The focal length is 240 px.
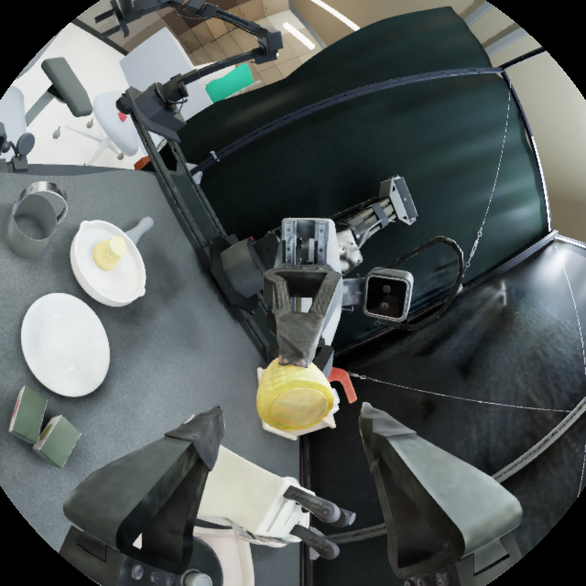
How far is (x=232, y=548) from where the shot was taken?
0.177 meters

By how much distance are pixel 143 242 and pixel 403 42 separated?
998 millimetres

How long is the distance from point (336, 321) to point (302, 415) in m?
0.130

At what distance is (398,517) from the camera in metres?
0.052

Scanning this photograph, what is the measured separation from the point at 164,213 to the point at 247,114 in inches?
17.53

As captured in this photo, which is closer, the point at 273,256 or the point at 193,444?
the point at 193,444

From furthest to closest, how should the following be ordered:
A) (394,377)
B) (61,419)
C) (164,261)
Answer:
(394,377)
(164,261)
(61,419)

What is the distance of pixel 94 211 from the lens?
24.4 cm

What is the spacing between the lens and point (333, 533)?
0.301 m

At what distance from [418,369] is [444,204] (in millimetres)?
520

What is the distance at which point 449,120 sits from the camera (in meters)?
0.529

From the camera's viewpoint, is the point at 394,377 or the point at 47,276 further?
the point at 394,377

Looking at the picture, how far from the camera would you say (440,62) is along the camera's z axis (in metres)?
0.453

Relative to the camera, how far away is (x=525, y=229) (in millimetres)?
646

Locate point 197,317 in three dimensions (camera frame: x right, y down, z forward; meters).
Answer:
(-0.171, 0.043, 0.407)

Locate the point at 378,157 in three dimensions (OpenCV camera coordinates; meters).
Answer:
(0.251, -0.399, 0.602)

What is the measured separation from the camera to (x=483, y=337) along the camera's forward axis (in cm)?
53.2
